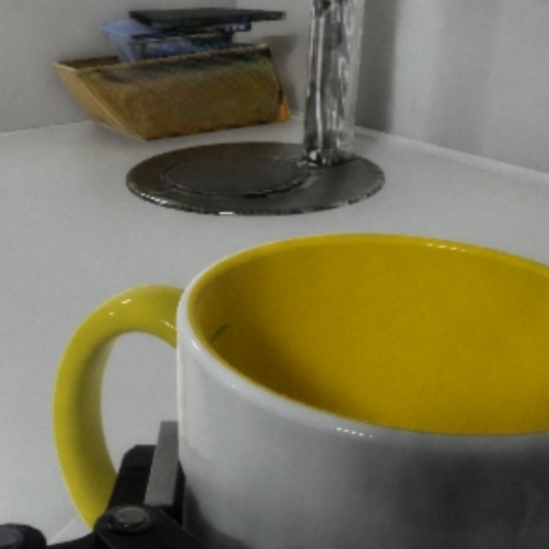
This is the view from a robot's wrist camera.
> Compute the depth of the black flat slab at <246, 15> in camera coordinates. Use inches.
30.0 in.
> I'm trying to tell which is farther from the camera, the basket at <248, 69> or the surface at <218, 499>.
The basket at <248, 69>.
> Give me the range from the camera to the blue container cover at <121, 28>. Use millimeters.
742 mm.
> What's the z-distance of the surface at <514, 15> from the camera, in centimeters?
62.0 cm.
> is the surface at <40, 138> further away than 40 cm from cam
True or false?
True.
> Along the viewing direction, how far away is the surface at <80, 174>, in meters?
0.638 m.
